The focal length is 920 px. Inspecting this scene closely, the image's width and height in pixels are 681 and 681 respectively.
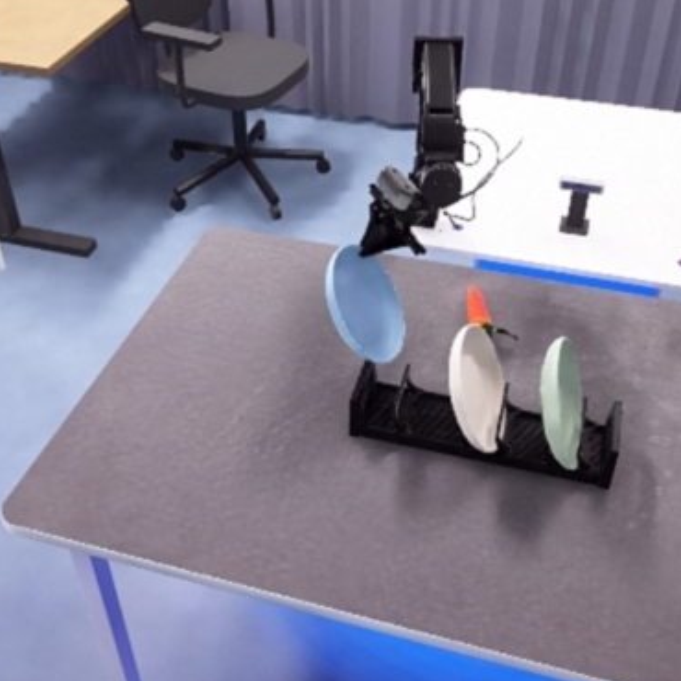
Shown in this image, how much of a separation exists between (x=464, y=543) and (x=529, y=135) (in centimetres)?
122.1

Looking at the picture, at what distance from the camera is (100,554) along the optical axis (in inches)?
52.48

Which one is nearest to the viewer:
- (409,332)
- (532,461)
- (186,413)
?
(532,461)

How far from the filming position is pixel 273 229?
10.695ft

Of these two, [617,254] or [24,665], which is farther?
[24,665]

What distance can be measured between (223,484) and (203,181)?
6.967 feet

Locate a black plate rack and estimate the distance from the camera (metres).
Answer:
(597, 459), 1.429 metres

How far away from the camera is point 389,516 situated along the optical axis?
4.470ft

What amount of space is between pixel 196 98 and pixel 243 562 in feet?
6.963

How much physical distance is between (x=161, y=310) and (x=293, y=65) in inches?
67.76

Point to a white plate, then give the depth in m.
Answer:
[475,348], 1.473 m

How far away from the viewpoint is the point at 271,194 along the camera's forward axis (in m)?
3.256

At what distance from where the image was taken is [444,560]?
1.305 metres

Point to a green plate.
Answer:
(562, 380)

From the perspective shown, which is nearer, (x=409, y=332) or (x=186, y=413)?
(x=186, y=413)

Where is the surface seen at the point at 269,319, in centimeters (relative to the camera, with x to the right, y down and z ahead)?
(-13.2, -4.0, 170.2)

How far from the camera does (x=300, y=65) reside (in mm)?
3176

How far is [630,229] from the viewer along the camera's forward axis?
6.291 ft

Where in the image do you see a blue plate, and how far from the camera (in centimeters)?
(357,295), 149.1 centimeters

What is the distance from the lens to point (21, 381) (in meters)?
2.674

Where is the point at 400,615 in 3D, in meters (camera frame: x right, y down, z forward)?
(0.080, 0.367, 1.239)
